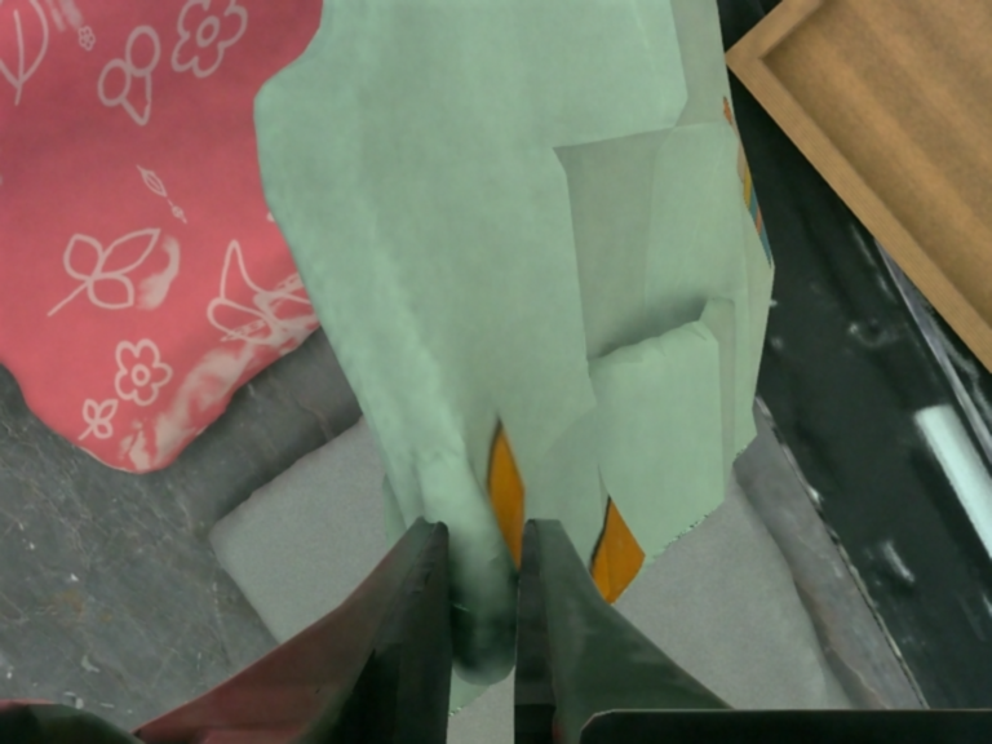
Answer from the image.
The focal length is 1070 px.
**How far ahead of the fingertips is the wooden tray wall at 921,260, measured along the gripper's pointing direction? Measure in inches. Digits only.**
6.8

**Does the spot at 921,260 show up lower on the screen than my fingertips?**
no

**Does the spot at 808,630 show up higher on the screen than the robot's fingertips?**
no

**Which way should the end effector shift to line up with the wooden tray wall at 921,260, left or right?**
right

